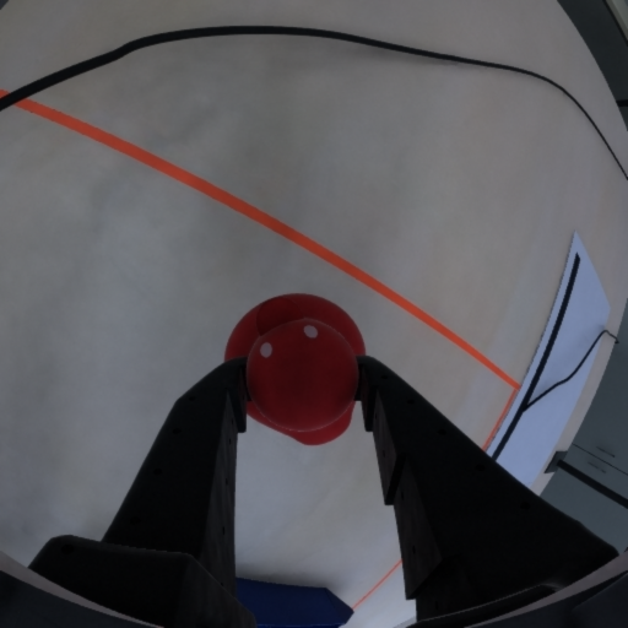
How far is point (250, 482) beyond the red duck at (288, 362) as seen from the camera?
The gap is 10.5 centimeters.

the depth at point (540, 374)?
25.6 centimeters or so.

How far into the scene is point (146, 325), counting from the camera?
I'd estimate 13.0 centimeters.

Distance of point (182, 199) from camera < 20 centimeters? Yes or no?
Yes

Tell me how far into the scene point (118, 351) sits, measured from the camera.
Somewhere near 12.7 centimeters.

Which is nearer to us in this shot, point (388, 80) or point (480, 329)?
The nearer one is point (388, 80).

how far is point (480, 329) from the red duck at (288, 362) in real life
About 19.1 centimeters apart.

